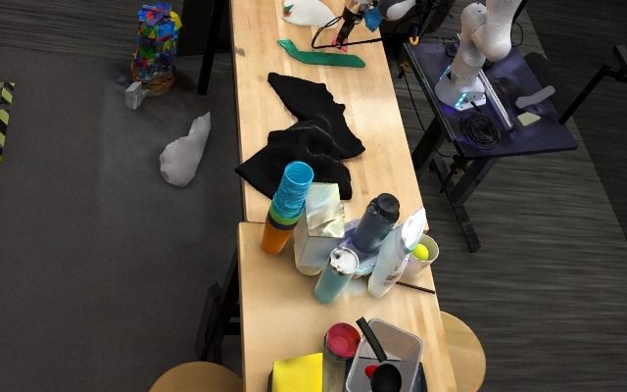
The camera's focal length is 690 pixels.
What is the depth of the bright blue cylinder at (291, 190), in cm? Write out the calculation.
Physical span ≈ 14.1 cm
Opposite edges: (285, 211), (302, 162)
Apparent span = √((302 − 285)² + (211 − 162)²) = 52 px
Distance = focal length × physical span ÷ apparent span = 690 × 14.1 ÷ 52 = 187.1 cm
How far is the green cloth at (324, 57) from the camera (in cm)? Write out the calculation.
Physical span ≈ 31.0 cm
Opposite edges: (284, 48), (363, 67)
Apparent span = √((363 − 284)² + (67 − 48)²) = 81 px
Distance = focal length × physical span ÷ apparent span = 690 × 31.0 ÷ 81 = 264.1 cm
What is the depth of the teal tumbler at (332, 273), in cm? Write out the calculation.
Physical span ≈ 7.5 cm
Opposite edges: (323, 269), (348, 282)
Apparent span = √((348 − 323)² + (282 − 269)²) = 28 px
Distance = focal length × physical span ÷ apparent span = 690 × 7.5 ÷ 28 = 184.8 cm
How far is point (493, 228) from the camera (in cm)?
369.7
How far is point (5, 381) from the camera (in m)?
2.576
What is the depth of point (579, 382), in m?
3.255
